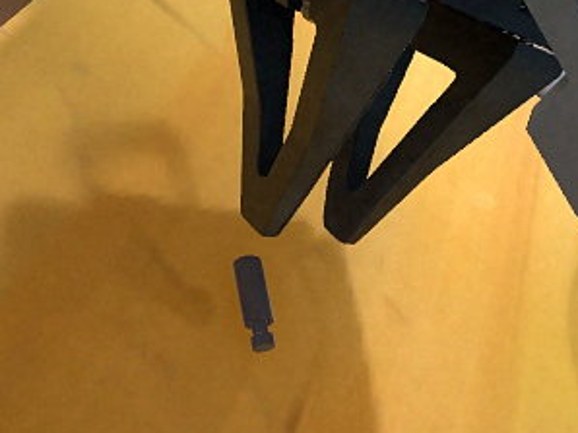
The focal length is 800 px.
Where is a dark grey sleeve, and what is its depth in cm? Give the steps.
Location: (256, 290)
Edge pixels: (245, 256), (258, 318)
Size in pixels = √((258 − 245)² + (318 − 256)²) = 63 px
True size ≈ 1.9 cm
Depth = focal length × true size ÷ size in pixels = 800 × 1.9 ÷ 63 = 24.1 cm
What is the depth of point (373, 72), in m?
0.183
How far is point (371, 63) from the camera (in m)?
0.180
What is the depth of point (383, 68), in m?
0.183
